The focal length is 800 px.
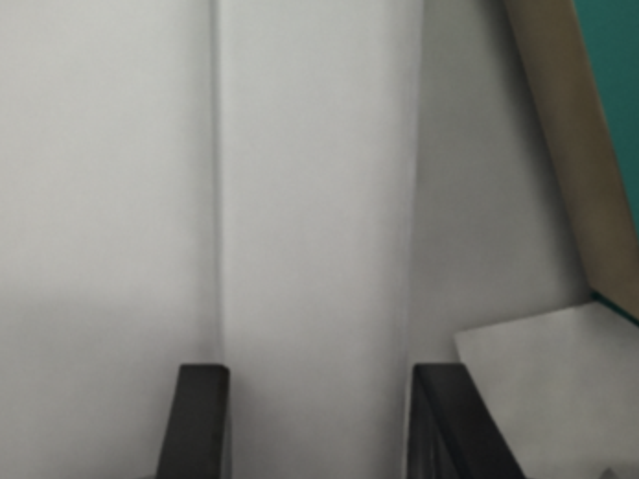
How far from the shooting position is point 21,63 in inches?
3.88

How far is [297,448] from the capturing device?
0.109 m

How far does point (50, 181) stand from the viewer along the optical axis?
102 mm

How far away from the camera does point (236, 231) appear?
10.1 centimetres

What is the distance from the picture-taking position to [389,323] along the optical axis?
0.105 m

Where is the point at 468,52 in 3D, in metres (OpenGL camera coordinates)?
(0.043, 0.054, -0.235)

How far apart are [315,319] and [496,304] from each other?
0.164 metres

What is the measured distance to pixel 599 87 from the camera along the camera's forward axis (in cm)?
19.9

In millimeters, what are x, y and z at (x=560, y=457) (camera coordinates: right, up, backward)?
(77, -70, -263)

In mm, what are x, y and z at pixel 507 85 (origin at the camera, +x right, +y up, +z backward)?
(55, 45, -239)

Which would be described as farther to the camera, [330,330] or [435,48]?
[435,48]

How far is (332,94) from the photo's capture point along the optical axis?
0.097 metres

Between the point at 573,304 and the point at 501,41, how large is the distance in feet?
0.285

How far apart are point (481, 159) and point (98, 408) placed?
0.532 feet

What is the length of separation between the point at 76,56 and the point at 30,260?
0.091ft

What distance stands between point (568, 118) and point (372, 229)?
0.139 m

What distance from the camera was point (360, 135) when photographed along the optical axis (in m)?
0.099

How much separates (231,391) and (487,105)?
0.520 ft

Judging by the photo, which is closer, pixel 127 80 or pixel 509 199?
pixel 127 80

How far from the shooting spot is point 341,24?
95 mm
